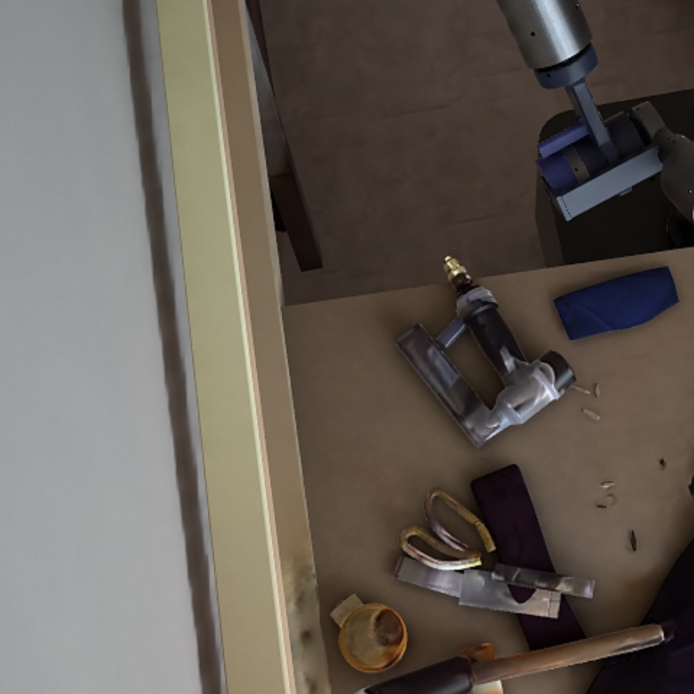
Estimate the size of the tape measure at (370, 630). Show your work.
Physical span: about 7.4 cm
Endpoints: (363, 604), (382, 672)
Span in pixels = sqrt((382 - 363)^2 + (672 - 604)^2) = 71 px
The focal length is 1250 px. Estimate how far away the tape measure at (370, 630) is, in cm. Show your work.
Depth = focal length * physical span / span in pixels = 1250 * 7.4 / 71 = 130.3 cm
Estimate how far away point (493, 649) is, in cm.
137.3
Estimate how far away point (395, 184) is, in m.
2.727
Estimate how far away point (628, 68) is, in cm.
284.8
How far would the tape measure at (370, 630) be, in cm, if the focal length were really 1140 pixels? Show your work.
Depth = focal length * physical span / span in pixels = 1140 * 7.4 / 71 = 118.8 cm
